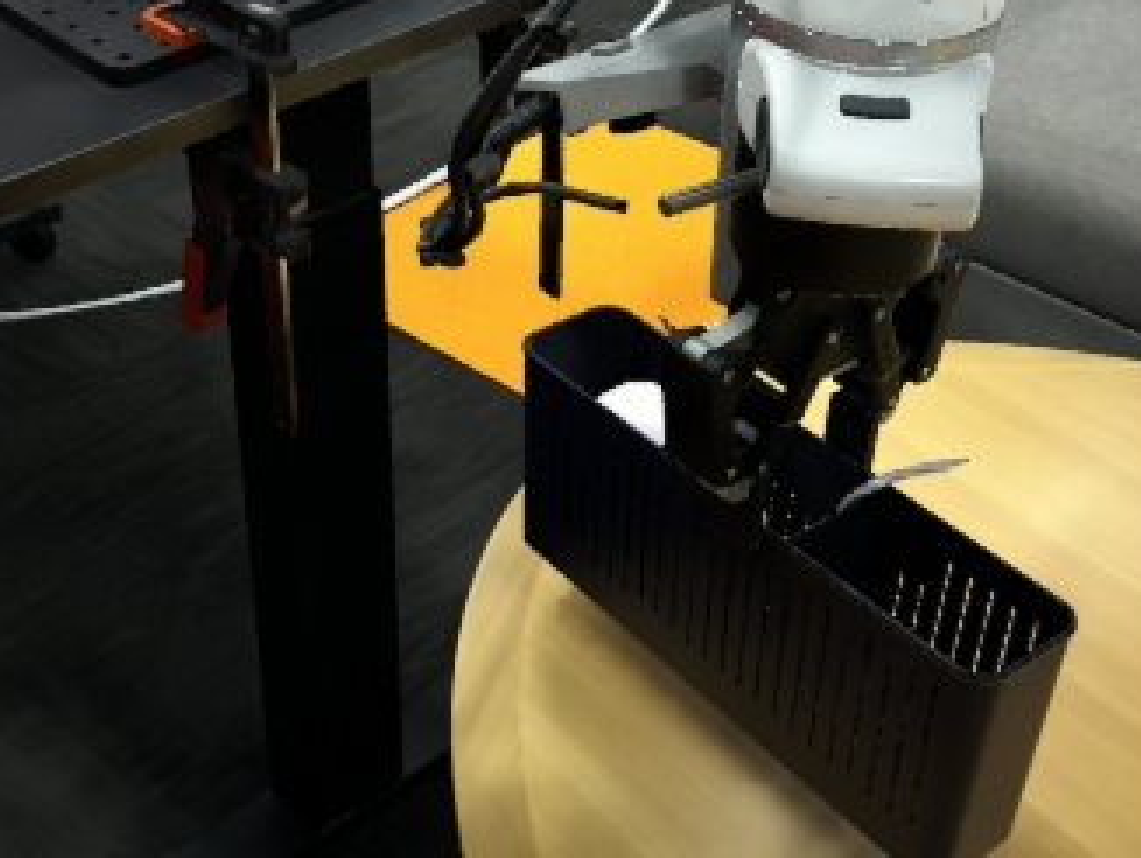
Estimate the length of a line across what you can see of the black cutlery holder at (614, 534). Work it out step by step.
Real size ≈ 25.2 cm
Edges: (525, 426), (1031, 764)
Size in the image = √((1031 − 525)² + (764 − 426)²) = 609 px
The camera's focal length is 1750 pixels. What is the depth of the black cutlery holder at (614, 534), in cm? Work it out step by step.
Depth = focal length × real size / size in the image = 1750 × 25.2 / 609 = 72.4 cm
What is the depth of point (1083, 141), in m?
1.51
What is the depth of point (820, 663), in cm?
67.1
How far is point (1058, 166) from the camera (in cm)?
147.8
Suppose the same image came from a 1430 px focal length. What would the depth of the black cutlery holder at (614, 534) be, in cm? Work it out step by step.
Depth = focal length × real size / size in the image = 1430 × 25.2 / 609 = 59.2 cm
